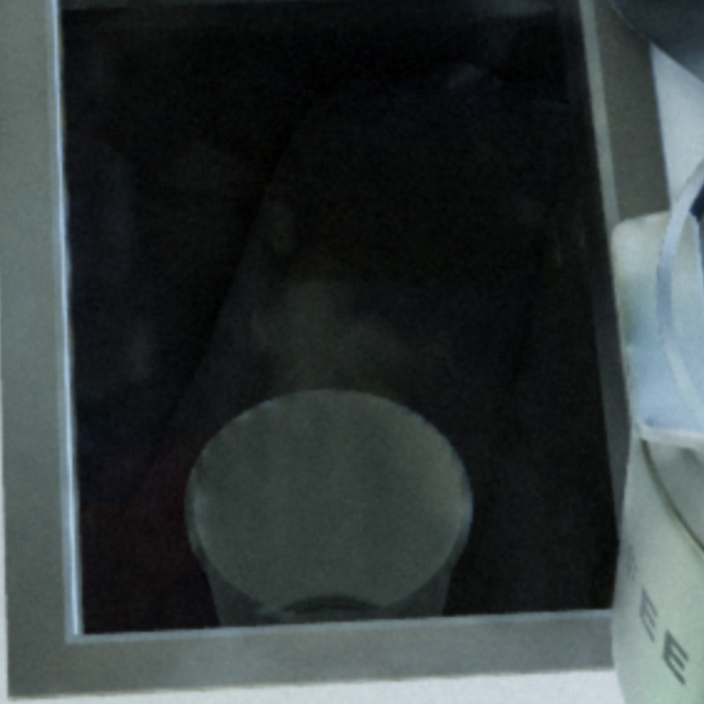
At what distance from the camera does the surface at 506,292 appear?
A) 2.47 meters
B) 1.49 meters

B

Pick the nearer of the surface at 327,565 and the surface at 155,687.
A) the surface at 155,687
B) the surface at 327,565

A

If I'm looking through this camera, how far away is the surface at 687,215?
A) 0.43 meters
B) 0.22 meters
C) 0.86 meters

C

I want to know how far the surface at 302,511 is from the camera.
A) 2.76 meters
B) 1.47 meters
C) 5.21 meters

B

Report the depth value at the surface at 43,655.
A) 1.18 meters
B) 0.64 meters

A

The surface at 60,83 is how far from the camera?
A) 1.29 meters
B) 2.81 meters

A

